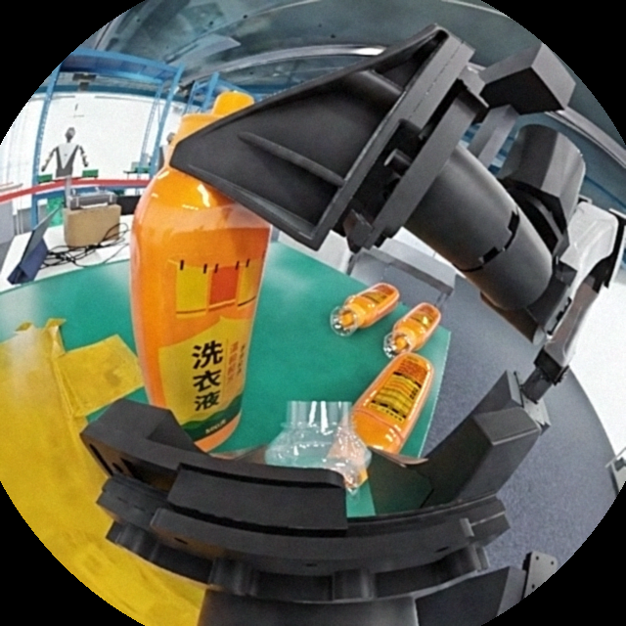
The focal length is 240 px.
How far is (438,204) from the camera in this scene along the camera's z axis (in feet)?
0.29

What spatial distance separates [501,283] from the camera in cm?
10.6

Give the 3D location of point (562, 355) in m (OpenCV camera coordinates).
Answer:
(0.477, 0.081, 0.287)

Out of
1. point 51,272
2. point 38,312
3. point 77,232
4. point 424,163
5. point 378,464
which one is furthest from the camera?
point 77,232

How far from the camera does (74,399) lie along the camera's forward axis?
0.19m

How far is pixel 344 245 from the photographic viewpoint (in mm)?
1592

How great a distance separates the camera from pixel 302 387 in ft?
1.20

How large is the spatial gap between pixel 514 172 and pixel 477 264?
6.7 centimetres

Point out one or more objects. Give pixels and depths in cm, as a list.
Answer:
- tablet (43, 248): 39.5 cm
- orange bottle (368, 301): 55.0 cm

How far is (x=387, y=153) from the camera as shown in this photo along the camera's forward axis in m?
0.09

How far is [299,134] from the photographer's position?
0.240 feet

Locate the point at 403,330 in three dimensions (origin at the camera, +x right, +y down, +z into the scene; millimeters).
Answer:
(197, 37, 508)

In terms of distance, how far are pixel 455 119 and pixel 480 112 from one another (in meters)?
0.08

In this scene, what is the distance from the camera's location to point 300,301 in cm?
61.0

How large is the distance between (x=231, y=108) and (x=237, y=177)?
0.05 metres

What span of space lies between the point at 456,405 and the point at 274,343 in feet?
5.73

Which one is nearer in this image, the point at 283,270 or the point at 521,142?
the point at 521,142

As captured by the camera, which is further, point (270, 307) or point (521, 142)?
point (270, 307)
